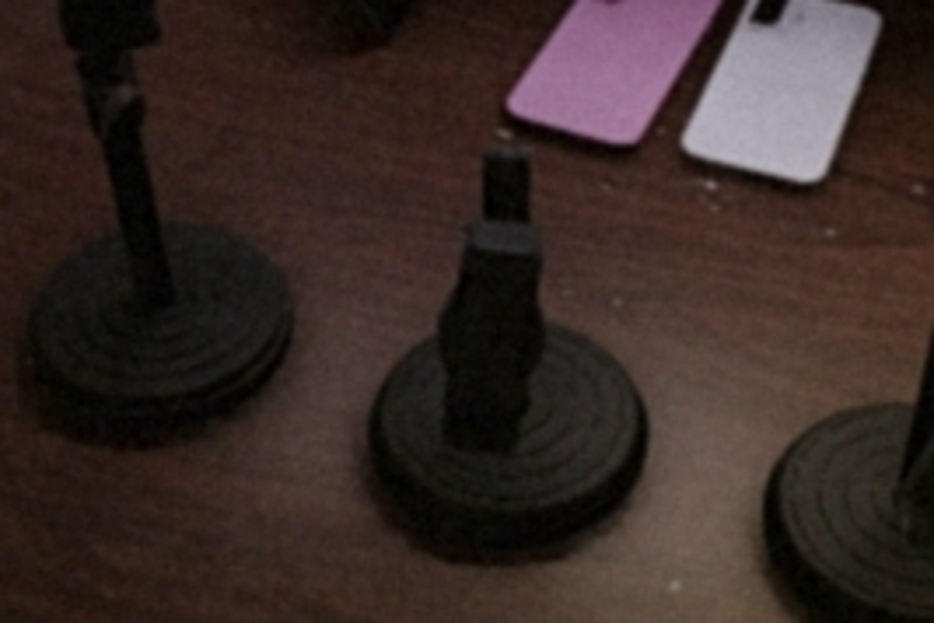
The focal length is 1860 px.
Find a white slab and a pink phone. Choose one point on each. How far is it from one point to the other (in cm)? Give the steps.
White slab: pixel (788, 113), depth ~ 91.2 cm
Pink phone: pixel (603, 40), depth ~ 95.5 cm
Gap in the image plane ~ 9.6 cm
Depth gap = 95.5 - 91.2 = 4.3 cm
Total distance = sqrt(gap in the image plane**2 + depth gap**2) = sqrt(9.6**2 + 4.3**2) = 10.5 cm
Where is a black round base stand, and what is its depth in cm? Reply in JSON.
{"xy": [113, 320], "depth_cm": 78.6}
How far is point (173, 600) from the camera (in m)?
0.705
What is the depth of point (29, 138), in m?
0.908
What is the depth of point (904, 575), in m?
0.690
